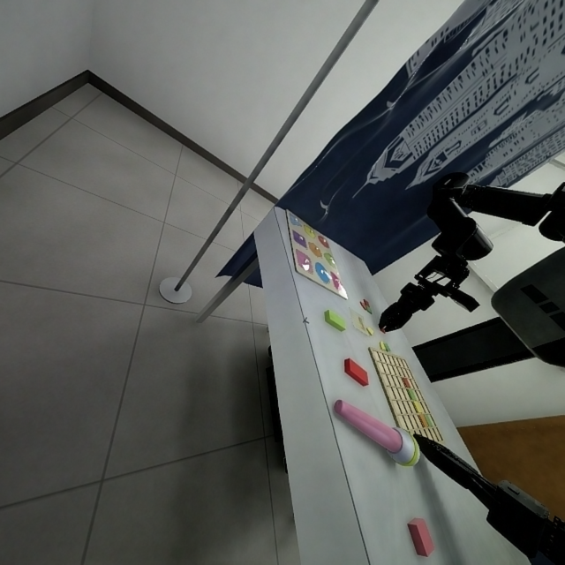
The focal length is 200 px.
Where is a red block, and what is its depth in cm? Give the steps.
Position in the image: (362, 375)
Endpoints: (344, 362), (368, 382)
Span in pixels = √((368 − 344)² + (382 − 362)²) = 31 px
Physical span ≈ 6.6 cm
Depth = focal length × physical span / span in pixels = 200 × 6.6 / 31 = 42.6 cm
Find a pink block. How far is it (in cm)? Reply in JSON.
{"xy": [419, 537], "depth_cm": 28.7}
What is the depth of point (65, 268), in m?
0.809
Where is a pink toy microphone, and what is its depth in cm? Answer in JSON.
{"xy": [405, 453], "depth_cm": 32.8}
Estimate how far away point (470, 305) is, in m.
0.498
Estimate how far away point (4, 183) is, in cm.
83.2
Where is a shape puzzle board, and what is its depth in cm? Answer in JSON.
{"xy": [309, 247], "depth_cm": 60.9}
